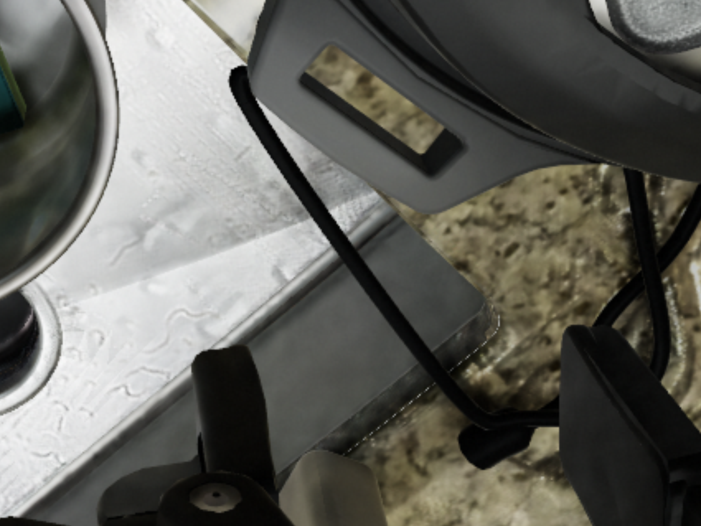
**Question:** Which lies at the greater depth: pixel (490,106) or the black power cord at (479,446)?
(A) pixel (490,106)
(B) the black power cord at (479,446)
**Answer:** (B) the black power cord at (479,446)

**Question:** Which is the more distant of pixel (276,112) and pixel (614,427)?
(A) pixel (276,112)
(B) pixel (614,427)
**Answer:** (A) pixel (276,112)

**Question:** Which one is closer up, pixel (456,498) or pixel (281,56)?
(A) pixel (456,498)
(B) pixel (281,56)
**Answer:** (B) pixel (281,56)

